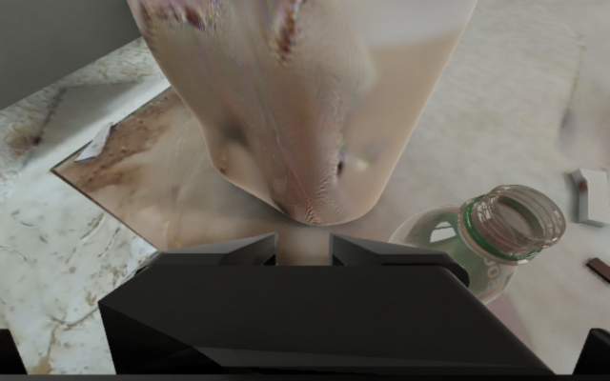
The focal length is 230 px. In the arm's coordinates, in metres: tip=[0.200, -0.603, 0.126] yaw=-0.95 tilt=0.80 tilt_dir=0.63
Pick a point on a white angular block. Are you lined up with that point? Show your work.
White angular block: pixel (599, 217)
Going straight down, the gripper lands at: (306, 286)
Offset right in the image ≈ 0.383 m
Offset up in the image ≈ 0.080 m
Image right, in the arm's axes = (cos(yaw), sin(yaw)) = (cos(-0.95), sin(-0.95)) = (0.582, -0.813)
Image up, in the arm's axes = (-sin(yaw), cos(yaw)) = (0.813, 0.582)
Move = offset right * image right + offset up * image up = 0.383 * (0.582, -0.813) + 0.080 * (0.813, 0.582) = (0.288, -0.265) m
Target = tip + move = (0.200, -0.603) + (0.288, -0.265) = (0.488, -0.868) m
Distance to move = sqrt(0.288^2 + (-0.265)^2) = 0.391 m
Lined up (within 0.02 m)? 0.391 >= 0.02, so no
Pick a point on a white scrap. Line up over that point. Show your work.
White scrap: pixel (94, 151)
Going straight down, the gripper lands at: (306, 286)
Offset right in the image ≈ -0.358 m
Offset up in the image ≈ 0.215 m
Image right, in the arm's axes = (cos(yaw), sin(yaw)) = (cos(-0.95), sin(-0.95)) = (0.582, -0.813)
Image up, in the arm's axes = (-sin(yaw), cos(yaw)) = (0.813, 0.582)
Move = offset right * image right + offset up * image up = -0.358 * (0.582, -0.813) + 0.215 * (0.813, 0.582) = (-0.034, 0.416) m
Target = tip + move = (0.200, -0.603) + (-0.034, 0.416) = (0.166, -0.187) m
Distance to move = sqrt((-0.034)^2 + 0.416^2) = 0.417 m
Lined up before moving (within 0.02 m)? 0.417 >= 0.02, so no
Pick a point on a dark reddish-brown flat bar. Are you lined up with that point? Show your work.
Dark reddish-brown flat bar: pixel (596, 263)
Going straight down, the gripper lands at: (306, 286)
Offset right in the image ≈ 0.351 m
Offset up in the image ≈ 0.023 m
Image right, in the arm's axes = (cos(yaw), sin(yaw)) = (cos(-0.95), sin(-0.95)) = (0.582, -0.813)
Image up, in the arm's axes = (-sin(yaw), cos(yaw)) = (0.813, 0.582)
Move = offset right * image right + offset up * image up = 0.351 * (0.582, -0.813) + 0.023 * (0.813, 0.582) = (0.223, -0.272) m
Target = tip + move = (0.200, -0.603) + (0.223, -0.272) = (0.423, -0.875) m
Distance to move = sqrt(0.223^2 + (-0.272)^2) = 0.352 m
Lined up (within 0.02 m)? 0.352 >= 0.02, so no
